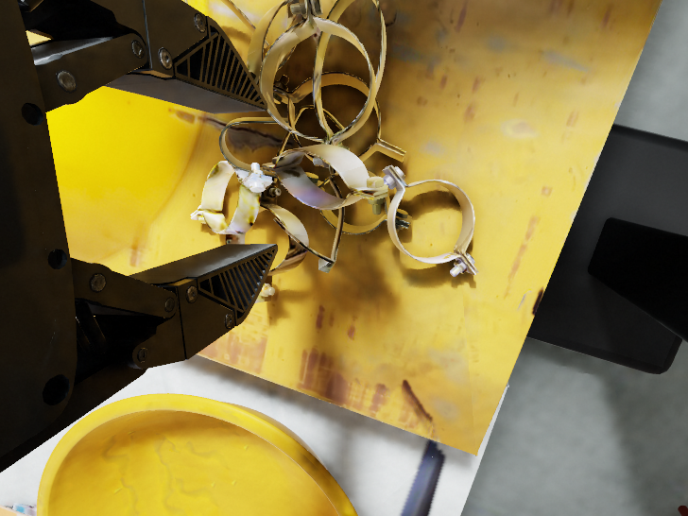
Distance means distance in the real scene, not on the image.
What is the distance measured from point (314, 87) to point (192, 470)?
0.531 metres

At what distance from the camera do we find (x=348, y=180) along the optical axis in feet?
0.720

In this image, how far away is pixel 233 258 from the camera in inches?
6.51

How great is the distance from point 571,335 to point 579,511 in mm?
746

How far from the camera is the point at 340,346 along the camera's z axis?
0.358 meters

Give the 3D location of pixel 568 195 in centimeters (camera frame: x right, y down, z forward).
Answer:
(17.1, -4.8, 28.5)

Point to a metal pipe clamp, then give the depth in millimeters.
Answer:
(460, 255), 292 millimeters

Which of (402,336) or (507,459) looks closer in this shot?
(402,336)

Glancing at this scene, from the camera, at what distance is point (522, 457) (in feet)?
4.255

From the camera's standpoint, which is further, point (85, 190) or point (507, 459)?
point (507, 459)

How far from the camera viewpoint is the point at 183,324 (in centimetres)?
13.0

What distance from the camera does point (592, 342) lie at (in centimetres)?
96.5

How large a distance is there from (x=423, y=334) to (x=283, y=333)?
0.414 ft

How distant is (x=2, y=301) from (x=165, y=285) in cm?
6.2

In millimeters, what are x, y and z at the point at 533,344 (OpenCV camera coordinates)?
(600, 273, 1211)

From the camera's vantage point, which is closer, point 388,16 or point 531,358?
point 388,16

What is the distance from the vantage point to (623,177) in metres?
0.871

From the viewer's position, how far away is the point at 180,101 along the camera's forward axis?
0.160 meters
